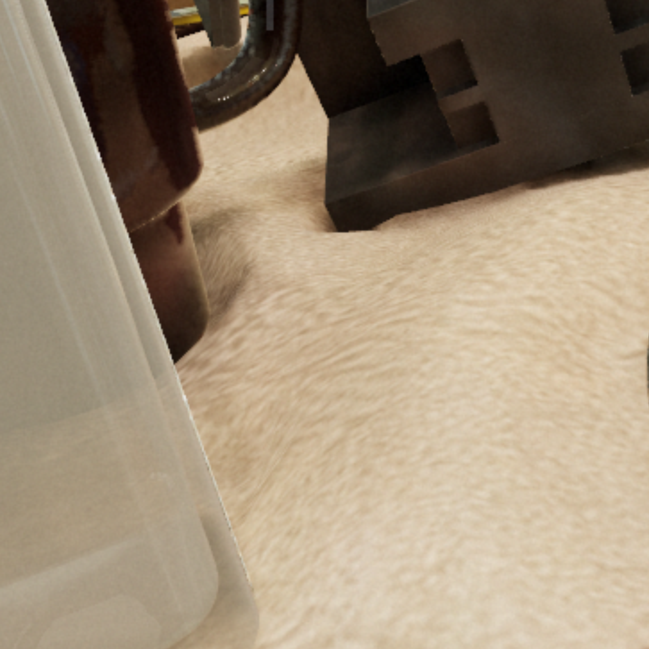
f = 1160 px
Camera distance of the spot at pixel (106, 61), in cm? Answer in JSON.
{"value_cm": 16.6}
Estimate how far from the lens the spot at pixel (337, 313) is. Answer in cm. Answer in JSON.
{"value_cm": 17.1}
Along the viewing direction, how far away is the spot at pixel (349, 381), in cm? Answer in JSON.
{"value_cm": 14.7}
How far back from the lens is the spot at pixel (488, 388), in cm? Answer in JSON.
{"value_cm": 13.6}
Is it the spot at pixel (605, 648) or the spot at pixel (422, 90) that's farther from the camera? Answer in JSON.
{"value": "spot at pixel (422, 90)"}
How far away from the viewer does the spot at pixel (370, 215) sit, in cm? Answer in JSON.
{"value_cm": 23.4}
